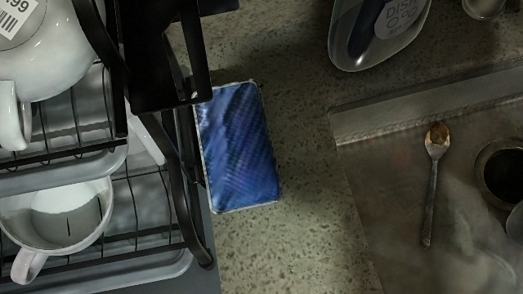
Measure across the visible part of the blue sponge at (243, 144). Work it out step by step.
Physical span ≈ 7.2 cm
Edges: (203, 153), (267, 139)
Apparent span = √((267 - 203)² + (153 - 139)²) = 66 px
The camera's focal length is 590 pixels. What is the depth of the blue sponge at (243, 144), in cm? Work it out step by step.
Distance from the camera = focal length · physical span / apparent span = 590 · 7.2 / 66 = 64.4 cm
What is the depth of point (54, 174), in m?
0.42
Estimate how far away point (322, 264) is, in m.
0.66
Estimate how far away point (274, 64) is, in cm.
75.8
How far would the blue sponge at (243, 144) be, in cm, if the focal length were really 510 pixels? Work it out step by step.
Distance from the camera = focal length · physical span / apparent span = 510 · 7.2 / 66 = 55.6 cm
